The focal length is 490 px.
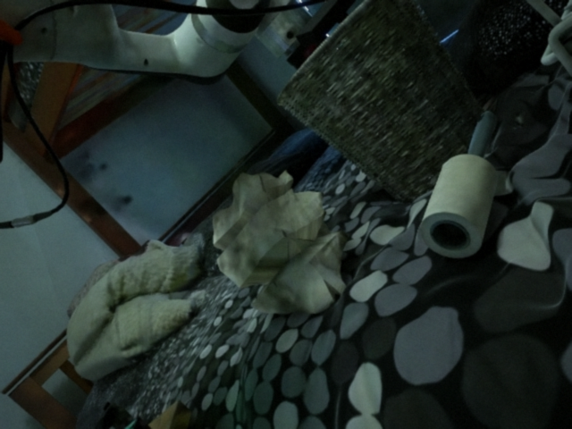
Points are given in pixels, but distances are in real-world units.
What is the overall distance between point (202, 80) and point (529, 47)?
521 mm

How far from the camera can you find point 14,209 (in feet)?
5.796

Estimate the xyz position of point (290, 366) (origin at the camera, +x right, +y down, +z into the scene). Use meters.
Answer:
(0.006, 0.189, 0.608)

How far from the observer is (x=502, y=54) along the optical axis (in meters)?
0.806

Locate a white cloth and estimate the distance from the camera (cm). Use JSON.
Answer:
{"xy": [296, 268], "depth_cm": 67.8}

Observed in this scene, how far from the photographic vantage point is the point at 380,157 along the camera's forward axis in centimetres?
76.2

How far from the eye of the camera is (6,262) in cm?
170.5

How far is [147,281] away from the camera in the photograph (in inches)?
53.76

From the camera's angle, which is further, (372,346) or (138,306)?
(138,306)

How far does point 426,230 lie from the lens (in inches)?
19.87

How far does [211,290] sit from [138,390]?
28.7 cm

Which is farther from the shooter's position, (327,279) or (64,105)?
(64,105)

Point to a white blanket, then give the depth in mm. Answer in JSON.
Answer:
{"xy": [142, 318], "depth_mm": 1200}

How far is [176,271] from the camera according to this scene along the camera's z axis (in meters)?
1.402

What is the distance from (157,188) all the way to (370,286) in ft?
5.398

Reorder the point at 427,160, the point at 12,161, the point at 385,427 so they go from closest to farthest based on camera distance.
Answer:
the point at 385,427
the point at 427,160
the point at 12,161

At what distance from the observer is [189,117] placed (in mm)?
2280

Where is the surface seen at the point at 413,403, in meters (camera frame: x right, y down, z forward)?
(0.108, 0.160, 0.416)

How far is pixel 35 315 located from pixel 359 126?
146.1 cm

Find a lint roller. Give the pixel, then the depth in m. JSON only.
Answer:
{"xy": [466, 188], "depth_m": 0.500}
